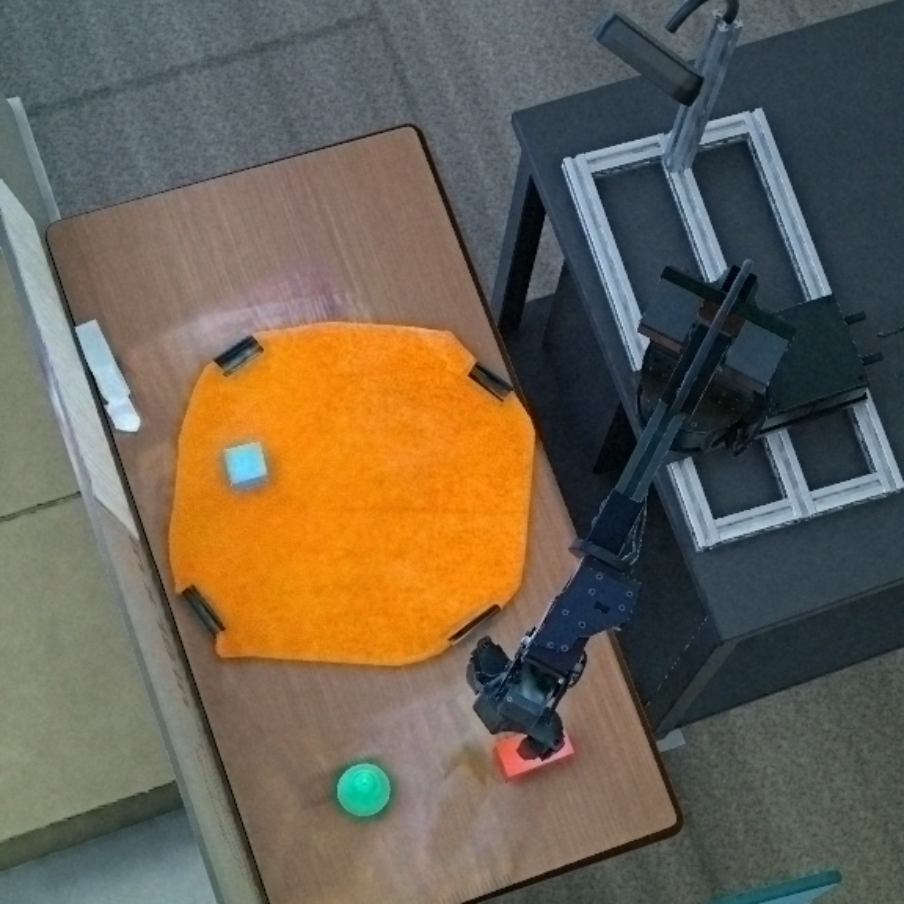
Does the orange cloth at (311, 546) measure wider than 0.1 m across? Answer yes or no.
Yes
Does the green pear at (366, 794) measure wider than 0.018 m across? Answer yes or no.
Yes
